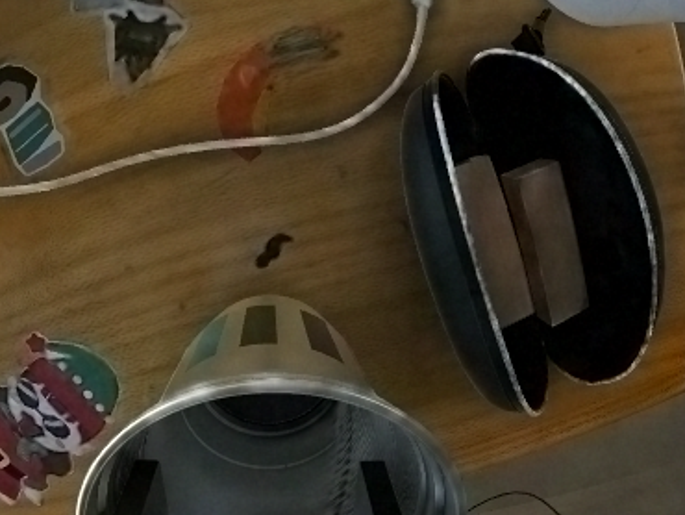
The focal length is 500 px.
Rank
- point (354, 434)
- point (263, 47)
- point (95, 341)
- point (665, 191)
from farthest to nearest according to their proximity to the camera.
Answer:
point (665, 191), point (95, 341), point (263, 47), point (354, 434)

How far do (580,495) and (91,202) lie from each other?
184.7cm

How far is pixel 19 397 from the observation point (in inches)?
8.98

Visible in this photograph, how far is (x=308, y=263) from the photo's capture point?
23.3 cm

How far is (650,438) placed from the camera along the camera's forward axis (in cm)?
149.5

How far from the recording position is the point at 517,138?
22.4 centimetres

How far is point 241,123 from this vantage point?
8.42 inches

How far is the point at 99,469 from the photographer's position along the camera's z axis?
90mm

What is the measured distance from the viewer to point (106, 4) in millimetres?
191

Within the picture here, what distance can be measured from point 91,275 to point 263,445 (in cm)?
11.7

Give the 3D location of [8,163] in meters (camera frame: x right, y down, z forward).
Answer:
(-0.159, -0.053, 0.201)

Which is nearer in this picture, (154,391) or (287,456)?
(287,456)

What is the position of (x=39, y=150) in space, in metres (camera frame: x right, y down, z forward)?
(-0.140, -0.057, 0.202)

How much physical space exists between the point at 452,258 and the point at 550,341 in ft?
0.367

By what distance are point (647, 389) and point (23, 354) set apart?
38.2 centimetres

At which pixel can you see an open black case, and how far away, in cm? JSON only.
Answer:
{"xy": [626, 301], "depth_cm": 22.0}

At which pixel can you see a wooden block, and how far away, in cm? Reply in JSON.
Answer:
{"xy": [534, 223], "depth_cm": 21.1}

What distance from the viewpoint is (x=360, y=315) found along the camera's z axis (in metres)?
0.242
